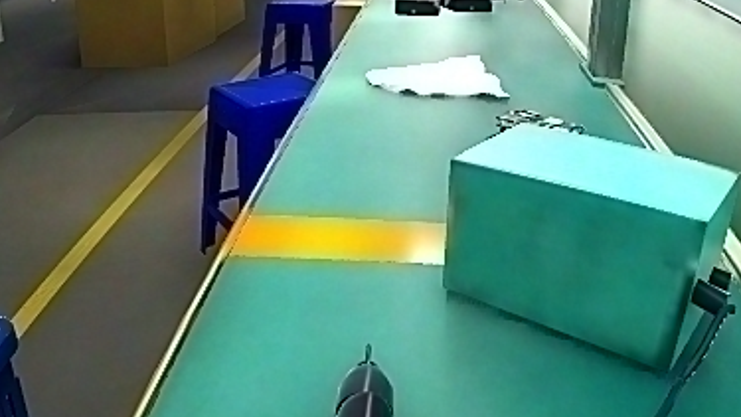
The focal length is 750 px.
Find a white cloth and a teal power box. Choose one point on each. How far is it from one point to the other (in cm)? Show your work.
White cloth: at (396, 80), depth ~ 84.5 cm
Teal power box: at (587, 204), depth ~ 37.3 cm
Difference across the image ~ 23.5 cm
Depth difference = 84.5 - 37.3 = 47.2 cm
Distance = sqrt(difference across the image**2 + depth difference**2) = sqrt(23.5**2 + 47.2**2) = 52.7 cm
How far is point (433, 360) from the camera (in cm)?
40.5
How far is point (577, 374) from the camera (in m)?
0.394
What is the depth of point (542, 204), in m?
0.391
